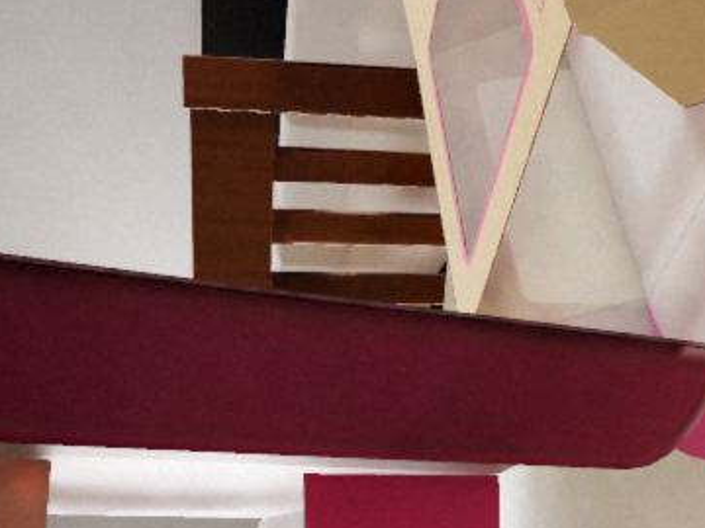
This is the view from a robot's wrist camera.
> what is distance of the point at (453, 450) to the camera
Tell me briefly.
Approximately 8.0 cm.
> what is distance of the point at (557, 167) to the camera
Tell me briefly.
Approximately 24.7 cm.
> what is distance of the point at (613, 42) to the camera
Tell me briefly.
Approximately 14.7 cm.
> what is distance of the point at (641, 366) to the camera
Tell me briefly.
Approximately 8.5 cm.
> what is distance of the point at (698, 450) to the camera
Tell me briefly.
Approximately 17.5 cm.
